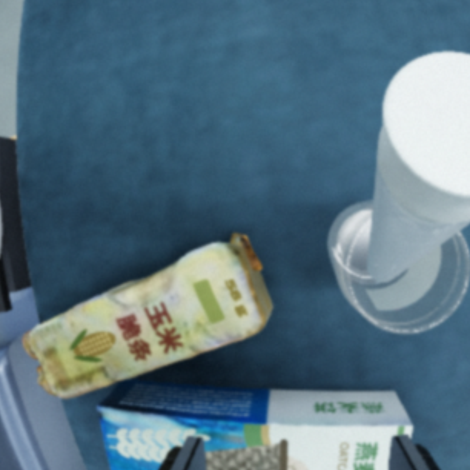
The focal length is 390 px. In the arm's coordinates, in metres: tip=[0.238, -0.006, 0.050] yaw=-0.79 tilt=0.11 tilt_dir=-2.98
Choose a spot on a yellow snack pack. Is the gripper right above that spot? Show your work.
Yellow snack pack: pixel (128, 314)
Where the gripper would land: (303, 363)
Gap right in the image: about -0.105 m
Gap up in the image: about 0.048 m
Image right, in the arm's axes = (cos(yaw), sin(yaw)) = (cos(-0.79), sin(-0.79)) = (0.704, -0.710)
Image up, in the arm's axes = (-sin(yaw), cos(yaw)) = (0.710, 0.704)
Move = gap right * image right + gap up * image up = -0.105 * (0.704, -0.710) + 0.048 * (0.710, 0.704) = (-0.040, 0.108) m
New position = tip + move = (0.238, -0.006) + (-0.040, 0.108) = (0.198, 0.102) m
Length of the move = sqrt((-0.040)^2 + 0.108^2) = 0.115 m
Lined up (within 0.02 m)? 0.115 >= 0.02, so no
